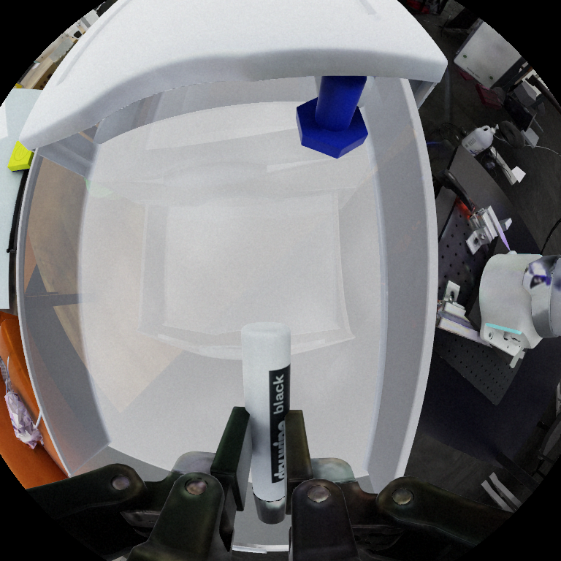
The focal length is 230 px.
**Question:** From the camera's point of view, is point (426, 445) more than 3 metres away?
**Answer:** nope

**Question:** Between point (286, 417) and point (452, 432), how far is it, in metres?
**Answer:** I'd say 0.582 metres.

**Question:** Is point (452, 432) located more distant from the camera compared to point (268, 445)?
**Answer:** yep

**Question:** I want to know how far point (426, 445) is from point (308, 143). (in metres)
**Answer:** My estimate is 1.826 metres.

